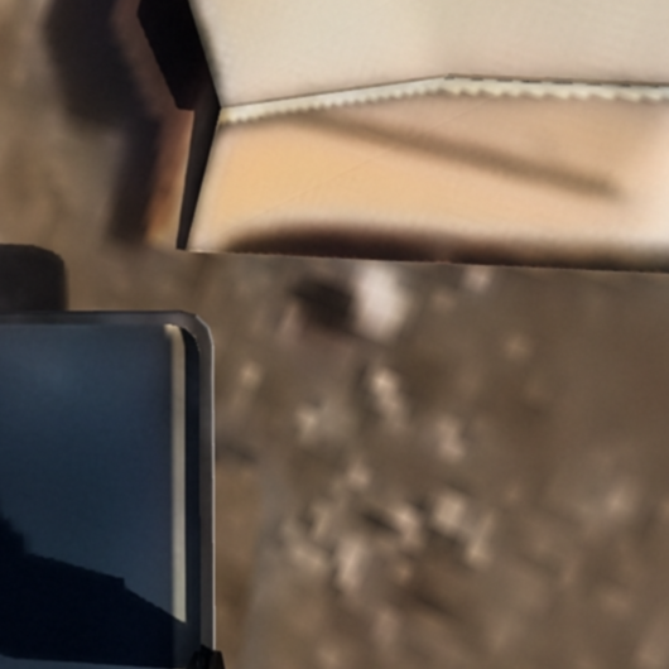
depth at point (109, 90)	5.7 inches
depth reading for point (574, 583)	6.6 inches
camera range to point (259, 30)	5.0 inches
point (598, 636) distance to camera	6.6 inches
range to point (217, 244)	5.9 inches
point (259, 30) to point (217, 244) straight line	2.7 inches
